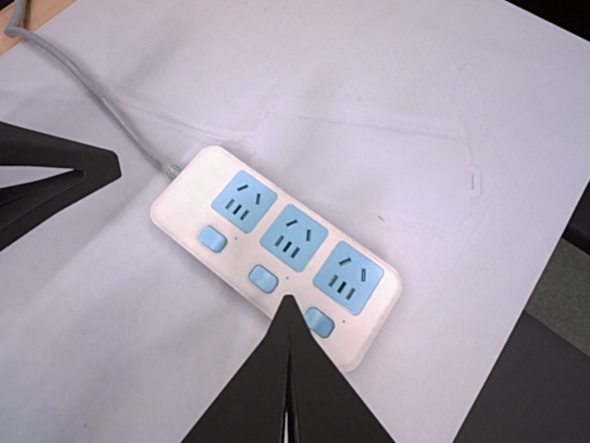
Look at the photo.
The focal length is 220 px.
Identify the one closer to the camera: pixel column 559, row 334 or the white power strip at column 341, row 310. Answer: white power strip at column 341, row 310
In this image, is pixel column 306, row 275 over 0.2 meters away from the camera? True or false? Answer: false
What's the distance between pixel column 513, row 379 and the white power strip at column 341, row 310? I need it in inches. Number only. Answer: 15.7
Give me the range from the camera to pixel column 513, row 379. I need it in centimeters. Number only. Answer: 33.4
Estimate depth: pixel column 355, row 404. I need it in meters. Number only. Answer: 0.046
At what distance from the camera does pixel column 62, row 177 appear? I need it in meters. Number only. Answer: 0.102
